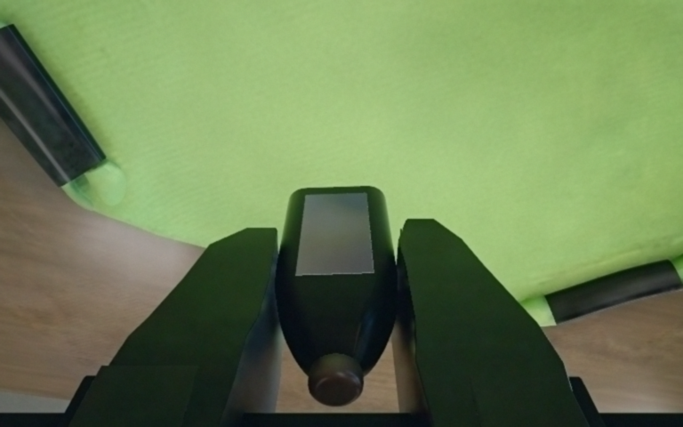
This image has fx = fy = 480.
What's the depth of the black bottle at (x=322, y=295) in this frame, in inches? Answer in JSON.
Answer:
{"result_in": 3.0}
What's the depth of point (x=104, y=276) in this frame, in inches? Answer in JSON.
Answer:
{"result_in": 7.5}
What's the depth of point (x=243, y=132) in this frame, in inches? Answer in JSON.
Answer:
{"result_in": 6.3}
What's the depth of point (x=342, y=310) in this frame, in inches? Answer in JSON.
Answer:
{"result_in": 2.9}
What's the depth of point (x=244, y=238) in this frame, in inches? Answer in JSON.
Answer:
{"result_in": 3.4}
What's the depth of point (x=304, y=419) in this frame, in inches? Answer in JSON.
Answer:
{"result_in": 2.4}
